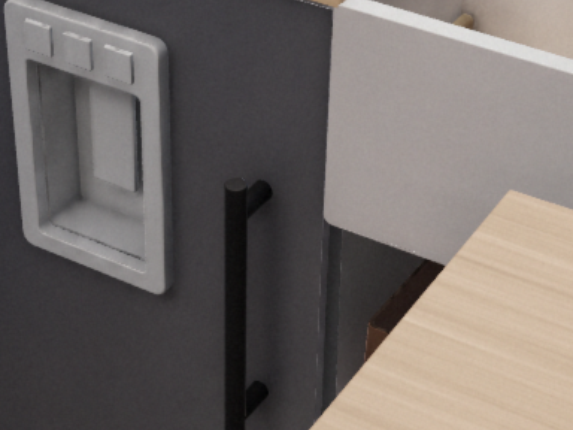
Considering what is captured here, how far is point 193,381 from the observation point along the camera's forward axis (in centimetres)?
111.9

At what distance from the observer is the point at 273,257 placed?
102.1 centimetres

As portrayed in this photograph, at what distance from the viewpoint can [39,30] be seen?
39.67 inches

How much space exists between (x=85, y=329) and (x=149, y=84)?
236 mm

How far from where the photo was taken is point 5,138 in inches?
43.18

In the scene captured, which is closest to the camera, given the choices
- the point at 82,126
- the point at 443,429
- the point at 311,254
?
the point at 443,429

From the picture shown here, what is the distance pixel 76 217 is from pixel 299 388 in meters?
0.19

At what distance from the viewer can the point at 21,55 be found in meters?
1.03

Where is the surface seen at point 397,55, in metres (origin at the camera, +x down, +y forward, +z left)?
(-0.084, 0.888, -0.059)

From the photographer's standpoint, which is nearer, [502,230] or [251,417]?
[502,230]

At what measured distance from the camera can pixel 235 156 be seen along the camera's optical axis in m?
0.99

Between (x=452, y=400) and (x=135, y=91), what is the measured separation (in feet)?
1.40

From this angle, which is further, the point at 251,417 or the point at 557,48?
the point at 251,417

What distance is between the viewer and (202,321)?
1.08 metres

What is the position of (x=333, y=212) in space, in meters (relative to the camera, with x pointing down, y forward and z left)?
(-0.001, 0.969, -0.027)

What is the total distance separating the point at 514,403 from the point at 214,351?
489 millimetres

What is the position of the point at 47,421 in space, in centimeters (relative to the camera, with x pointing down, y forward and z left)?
(15.3, 123.1, 17.7)

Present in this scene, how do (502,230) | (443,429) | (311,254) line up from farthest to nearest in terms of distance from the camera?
1. (311,254)
2. (502,230)
3. (443,429)

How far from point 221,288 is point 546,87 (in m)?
0.29

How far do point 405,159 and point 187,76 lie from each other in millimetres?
148

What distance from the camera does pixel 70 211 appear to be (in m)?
1.12

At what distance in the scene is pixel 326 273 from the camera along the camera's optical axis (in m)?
1.01
